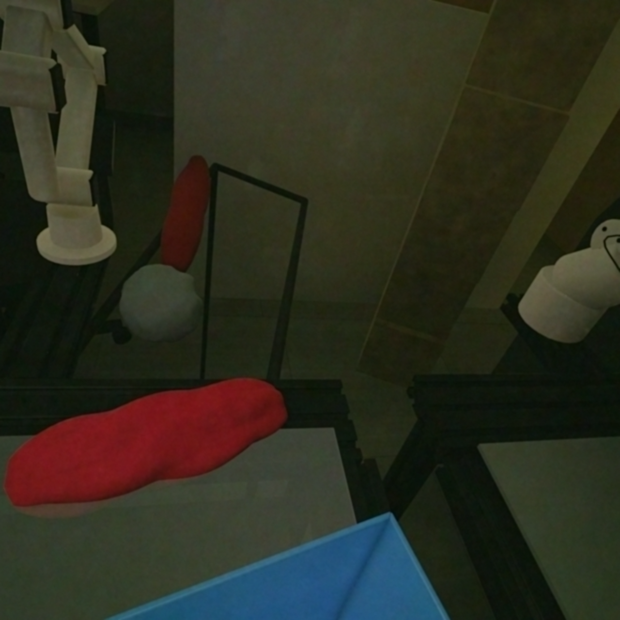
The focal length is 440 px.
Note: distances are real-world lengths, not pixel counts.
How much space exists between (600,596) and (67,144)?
642mm

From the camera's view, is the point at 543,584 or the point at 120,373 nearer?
the point at 543,584

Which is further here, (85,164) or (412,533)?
(412,533)

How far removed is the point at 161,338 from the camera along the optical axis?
0.477m

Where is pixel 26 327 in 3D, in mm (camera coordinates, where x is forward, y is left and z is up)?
(430, 276, -17)

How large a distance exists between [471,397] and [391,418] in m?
0.977

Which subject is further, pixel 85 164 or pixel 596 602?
pixel 85 164

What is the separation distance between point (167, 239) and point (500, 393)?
47.0 centimetres

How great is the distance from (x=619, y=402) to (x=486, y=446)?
22.2 centimetres

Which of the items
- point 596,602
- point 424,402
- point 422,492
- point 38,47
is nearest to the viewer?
point 596,602

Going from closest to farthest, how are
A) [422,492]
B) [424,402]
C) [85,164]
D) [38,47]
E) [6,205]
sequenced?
[38,47], [424,402], [85,164], [6,205], [422,492]

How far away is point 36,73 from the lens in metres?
0.336

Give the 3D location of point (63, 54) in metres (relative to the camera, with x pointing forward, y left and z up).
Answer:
(0.464, 0.259, 0.269)

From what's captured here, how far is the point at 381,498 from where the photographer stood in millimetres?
355

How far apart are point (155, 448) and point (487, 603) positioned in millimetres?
1063

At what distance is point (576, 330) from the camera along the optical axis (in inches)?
21.75

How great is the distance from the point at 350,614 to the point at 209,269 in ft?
2.982

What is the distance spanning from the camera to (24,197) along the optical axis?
3.567 feet

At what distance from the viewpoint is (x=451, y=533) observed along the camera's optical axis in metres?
1.146

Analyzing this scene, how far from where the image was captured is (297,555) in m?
0.206

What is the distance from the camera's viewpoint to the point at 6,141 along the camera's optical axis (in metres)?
1.058

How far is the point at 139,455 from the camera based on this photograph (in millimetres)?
314

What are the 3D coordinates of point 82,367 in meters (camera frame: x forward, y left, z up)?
(1.317, 0.682, -0.173)
